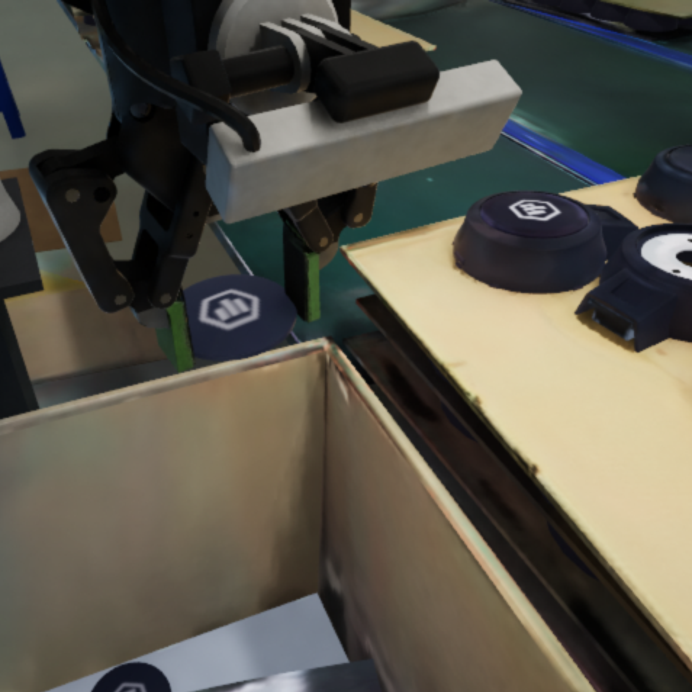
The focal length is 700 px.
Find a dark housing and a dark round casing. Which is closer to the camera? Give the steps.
Dark housing: pixel (628, 290), depth ≈ 38.2 cm
Dark round casing: pixel (509, 213), depth ≈ 43.5 cm
Compare the depths: 38.2 < 43.5
Closer to the camera: dark housing
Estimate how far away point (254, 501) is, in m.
0.51
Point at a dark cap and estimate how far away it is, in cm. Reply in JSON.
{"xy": [227, 327], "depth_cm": 32.6}
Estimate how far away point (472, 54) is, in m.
1.18
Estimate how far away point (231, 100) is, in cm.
19.8
